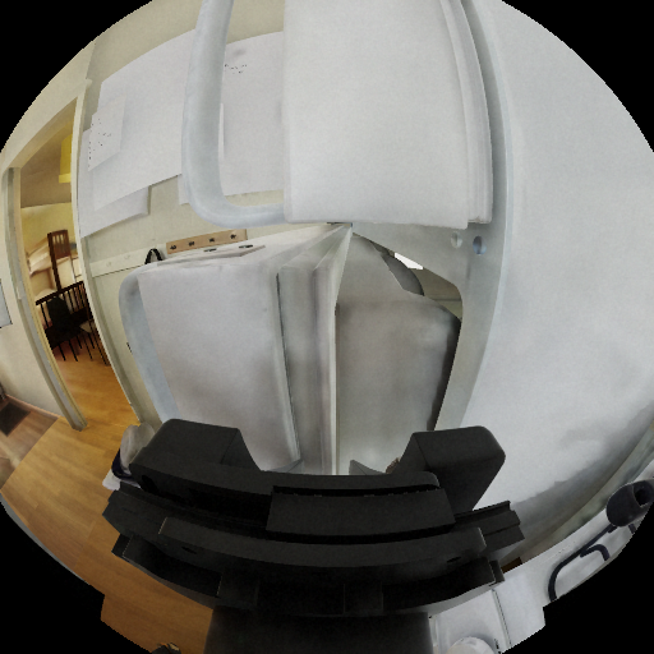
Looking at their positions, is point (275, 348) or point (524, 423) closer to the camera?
point (275, 348)

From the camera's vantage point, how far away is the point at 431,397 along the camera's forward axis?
0.566ft

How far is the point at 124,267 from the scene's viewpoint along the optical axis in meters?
0.797

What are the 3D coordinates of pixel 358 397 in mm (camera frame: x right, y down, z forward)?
(21, 47, 165)

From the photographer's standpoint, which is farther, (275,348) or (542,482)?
(542,482)

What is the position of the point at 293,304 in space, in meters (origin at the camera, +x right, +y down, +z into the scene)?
(-0.014, -0.009, 0.103)

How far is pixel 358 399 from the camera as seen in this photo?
0.543ft

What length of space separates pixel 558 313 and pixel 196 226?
3.110 feet

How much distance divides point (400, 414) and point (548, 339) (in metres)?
0.115

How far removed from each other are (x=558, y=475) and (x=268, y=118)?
106.3 centimetres

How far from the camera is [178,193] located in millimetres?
709

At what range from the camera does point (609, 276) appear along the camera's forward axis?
0.084 m

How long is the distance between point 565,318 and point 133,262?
1166 mm

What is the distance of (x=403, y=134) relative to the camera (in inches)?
2.70

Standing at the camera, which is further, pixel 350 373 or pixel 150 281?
pixel 350 373

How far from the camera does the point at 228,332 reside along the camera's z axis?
102 millimetres

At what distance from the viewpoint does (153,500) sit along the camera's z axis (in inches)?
1.32

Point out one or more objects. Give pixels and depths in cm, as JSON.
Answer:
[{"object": "freezer door", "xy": [404, 68], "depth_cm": 5.6}]
